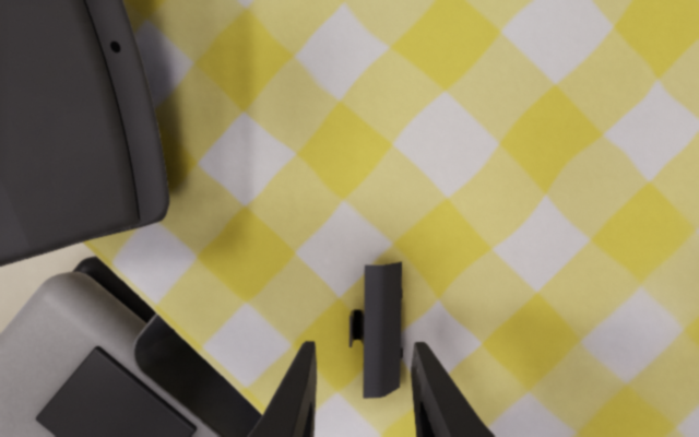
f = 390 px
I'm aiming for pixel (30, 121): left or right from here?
left

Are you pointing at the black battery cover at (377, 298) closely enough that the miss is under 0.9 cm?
nope

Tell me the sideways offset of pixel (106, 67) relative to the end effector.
left 8.2 cm

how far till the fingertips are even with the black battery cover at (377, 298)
4.1 cm

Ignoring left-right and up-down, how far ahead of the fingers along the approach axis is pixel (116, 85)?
5.7 cm

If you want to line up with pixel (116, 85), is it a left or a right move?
left

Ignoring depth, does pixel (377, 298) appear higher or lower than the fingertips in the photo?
higher

